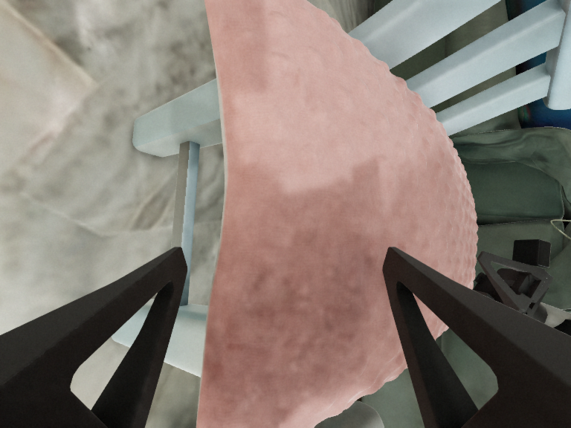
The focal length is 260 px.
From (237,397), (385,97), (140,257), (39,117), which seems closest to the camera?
(237,397)

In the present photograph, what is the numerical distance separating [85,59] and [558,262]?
966mm

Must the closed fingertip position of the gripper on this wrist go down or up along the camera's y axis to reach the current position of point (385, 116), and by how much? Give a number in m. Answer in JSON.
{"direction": "up", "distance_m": 0.075}

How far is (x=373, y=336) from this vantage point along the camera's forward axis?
13.0 centimetres

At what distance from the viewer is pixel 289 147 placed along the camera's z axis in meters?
0.109

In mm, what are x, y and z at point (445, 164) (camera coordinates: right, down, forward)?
(126, -39, 204)

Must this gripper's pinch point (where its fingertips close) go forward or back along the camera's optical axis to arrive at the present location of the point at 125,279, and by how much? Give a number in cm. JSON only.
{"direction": "back", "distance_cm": 3.5}

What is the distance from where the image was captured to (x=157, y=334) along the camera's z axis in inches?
3.72

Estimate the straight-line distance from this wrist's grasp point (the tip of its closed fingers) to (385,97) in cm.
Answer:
11.7

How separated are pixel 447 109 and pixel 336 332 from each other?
32.8 cm

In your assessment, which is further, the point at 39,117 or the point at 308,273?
the point at 39,117

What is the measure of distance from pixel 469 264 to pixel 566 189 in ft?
2.057

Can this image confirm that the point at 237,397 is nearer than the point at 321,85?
Yes

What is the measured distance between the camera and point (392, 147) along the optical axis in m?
0.148

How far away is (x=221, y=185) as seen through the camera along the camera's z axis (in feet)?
1.656

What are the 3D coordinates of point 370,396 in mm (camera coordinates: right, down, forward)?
(259, 555, 788)

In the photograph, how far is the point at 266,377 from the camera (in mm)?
103

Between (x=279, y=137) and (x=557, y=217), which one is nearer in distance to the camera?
(x=279, y=137)

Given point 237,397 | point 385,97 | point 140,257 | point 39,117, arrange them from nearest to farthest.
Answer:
1. point 237,397
2. point 385,97
3. point 39,117
4. point 140,257

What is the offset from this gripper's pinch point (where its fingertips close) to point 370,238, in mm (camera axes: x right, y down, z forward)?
(42, -8, 12)

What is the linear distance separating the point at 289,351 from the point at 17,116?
15.86 inches

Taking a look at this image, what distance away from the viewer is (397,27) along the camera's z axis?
0.612 ft

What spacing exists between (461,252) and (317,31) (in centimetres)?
20.3

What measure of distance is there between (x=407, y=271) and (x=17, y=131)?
0.423 meters

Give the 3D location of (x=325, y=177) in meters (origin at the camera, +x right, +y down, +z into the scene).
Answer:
(0.017, -0.016, 0.111)

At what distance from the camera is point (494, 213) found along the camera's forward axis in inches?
27.90

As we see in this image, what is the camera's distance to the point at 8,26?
298 millimetres
